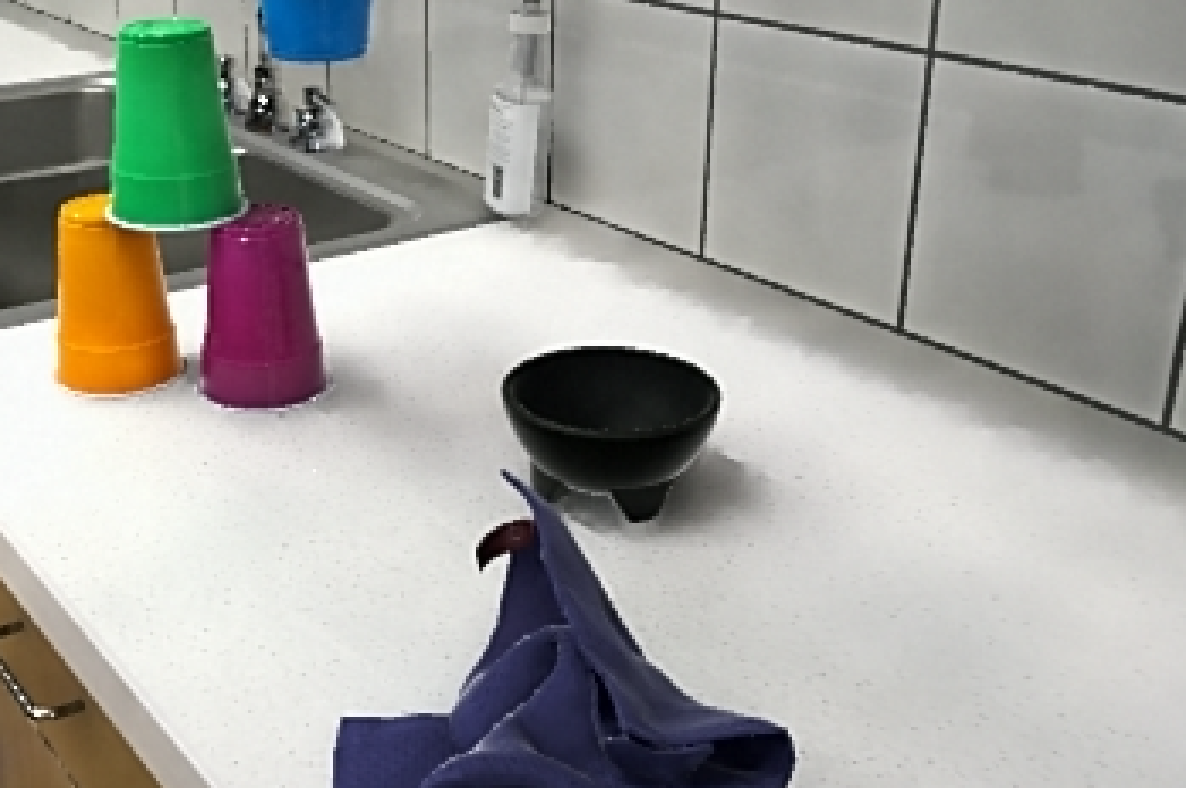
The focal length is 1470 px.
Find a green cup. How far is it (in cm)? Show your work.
Location: (198, 161)
Edge pixels: (176, 21), (176, 230)
Size in the image = 230 - 21 = 209 px
True size ≈ 13.0 cm
Distance from the camera = focal length * true size / size in the image = 1470 * 13.0 / 209 = 91.4 cm
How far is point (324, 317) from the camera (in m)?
1.101
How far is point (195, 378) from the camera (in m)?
0.995
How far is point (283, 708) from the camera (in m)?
0.651
